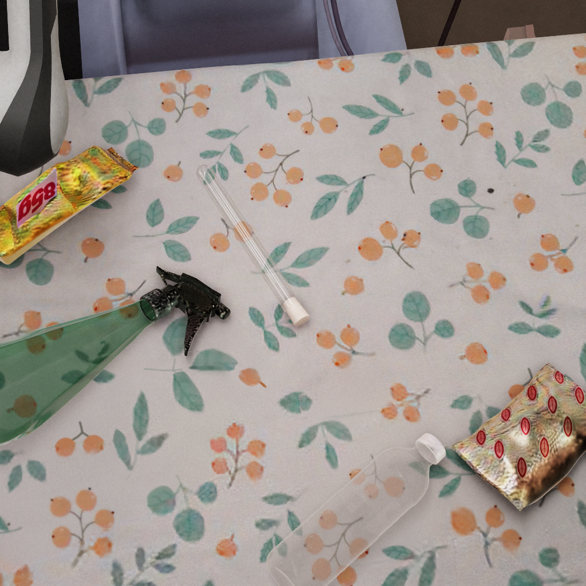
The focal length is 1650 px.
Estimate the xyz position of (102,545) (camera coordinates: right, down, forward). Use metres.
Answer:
(-0.190, 0.252, 1.655)

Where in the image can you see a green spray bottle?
(38, 362)

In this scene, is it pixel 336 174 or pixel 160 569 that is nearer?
pixel 160 569

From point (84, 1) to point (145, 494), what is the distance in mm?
926

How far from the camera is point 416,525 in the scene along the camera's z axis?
1.691 metres

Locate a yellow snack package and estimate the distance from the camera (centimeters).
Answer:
(58, 189), 177.1 centimeters

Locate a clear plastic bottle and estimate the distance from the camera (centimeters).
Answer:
(345, 535), 161.8 centimeters

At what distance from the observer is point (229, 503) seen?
5.528 feet

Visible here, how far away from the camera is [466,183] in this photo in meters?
1.867

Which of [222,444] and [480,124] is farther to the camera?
[480,124]

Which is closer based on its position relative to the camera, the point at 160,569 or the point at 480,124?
the point at 160,569

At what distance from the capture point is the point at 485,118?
1.906 meters

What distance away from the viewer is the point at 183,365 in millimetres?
1745

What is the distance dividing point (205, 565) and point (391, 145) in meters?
0.534

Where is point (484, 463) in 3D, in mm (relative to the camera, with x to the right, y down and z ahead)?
(195, 174, 1688)

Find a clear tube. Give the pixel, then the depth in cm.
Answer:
(226, 203), 180.9 cm

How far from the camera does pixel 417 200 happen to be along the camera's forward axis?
1853 mm

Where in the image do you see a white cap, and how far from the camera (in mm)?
(296, 314), 1760 mm

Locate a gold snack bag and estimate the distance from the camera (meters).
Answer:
(533, 451), 1.689 meters

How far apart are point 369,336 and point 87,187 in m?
0.342

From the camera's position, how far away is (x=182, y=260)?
1.799 meters

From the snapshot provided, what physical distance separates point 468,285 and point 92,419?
1.420 feet

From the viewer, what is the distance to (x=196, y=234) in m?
1.812
